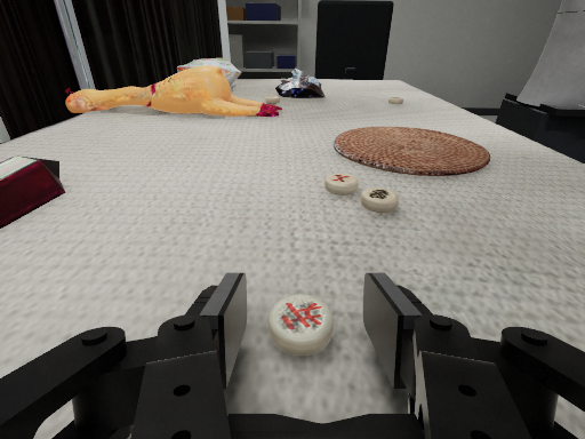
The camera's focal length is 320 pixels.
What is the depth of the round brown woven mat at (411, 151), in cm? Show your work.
Real size ~ 15.2 cm
Edge pixels: (333, 143), (490, 159)
Size in the image = sqrt((490 - 333)**2 + (159 - 143)**2) = 158 px
Depth = focal length * real size / size in the image = 320 * 15.2 / 158 = 30.8 cm
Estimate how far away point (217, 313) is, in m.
0.086
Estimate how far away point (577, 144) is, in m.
0.548
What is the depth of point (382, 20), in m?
1.686
